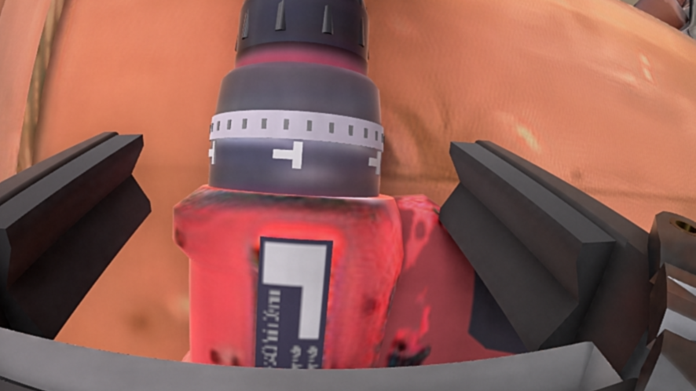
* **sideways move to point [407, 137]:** right by 4 centimetres
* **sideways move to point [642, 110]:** right by 19 centimetres
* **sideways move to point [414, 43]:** right by 5 centimetres
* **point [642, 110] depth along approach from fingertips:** 5 centimetres
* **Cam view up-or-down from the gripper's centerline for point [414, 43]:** up
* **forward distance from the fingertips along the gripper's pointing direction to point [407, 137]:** 4 centimetres
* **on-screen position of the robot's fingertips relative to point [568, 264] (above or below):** above
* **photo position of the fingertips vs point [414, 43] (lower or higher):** lower
